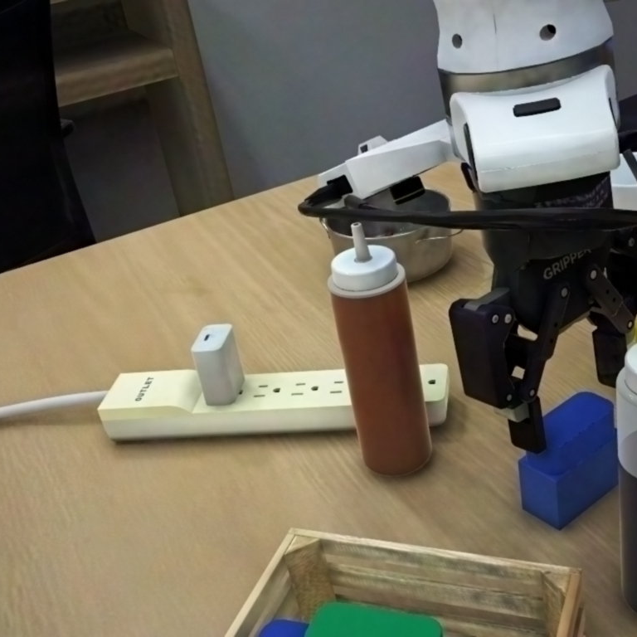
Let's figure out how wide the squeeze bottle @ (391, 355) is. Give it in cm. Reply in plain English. That'd be about 4.8 cm.
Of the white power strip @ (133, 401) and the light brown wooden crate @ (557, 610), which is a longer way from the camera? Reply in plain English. The white power strip is more distant.
